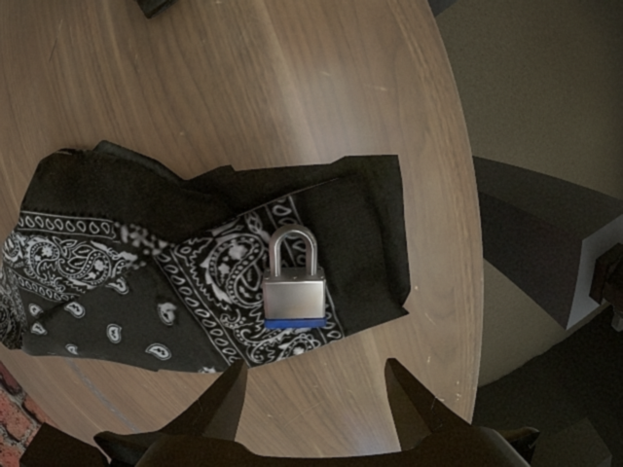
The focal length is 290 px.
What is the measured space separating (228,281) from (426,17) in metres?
0.231

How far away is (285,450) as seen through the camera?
30.2cm

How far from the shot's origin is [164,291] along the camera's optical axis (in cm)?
19.4

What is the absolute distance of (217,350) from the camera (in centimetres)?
20.9

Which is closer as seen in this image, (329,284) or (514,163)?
(329,284)

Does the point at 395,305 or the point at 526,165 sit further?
the point at 526,165

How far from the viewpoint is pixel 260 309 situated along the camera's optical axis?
0.203 metres

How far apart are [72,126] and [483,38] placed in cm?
135.3

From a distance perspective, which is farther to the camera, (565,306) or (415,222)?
(565,306)

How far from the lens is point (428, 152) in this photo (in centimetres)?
17.9

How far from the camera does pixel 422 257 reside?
0.207 meters

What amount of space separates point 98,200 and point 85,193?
0.044ft

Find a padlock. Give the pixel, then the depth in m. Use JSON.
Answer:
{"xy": [300, 307], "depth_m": 0.182}

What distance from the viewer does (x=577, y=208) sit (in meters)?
0.264

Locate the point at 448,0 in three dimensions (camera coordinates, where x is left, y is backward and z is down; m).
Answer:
(-0.270, -0.388, -0.460)

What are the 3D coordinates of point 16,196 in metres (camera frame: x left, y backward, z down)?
(0.285, -0.170, -0.036)

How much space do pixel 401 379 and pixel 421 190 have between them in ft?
0.424

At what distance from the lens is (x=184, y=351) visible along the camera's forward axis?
20.7cm
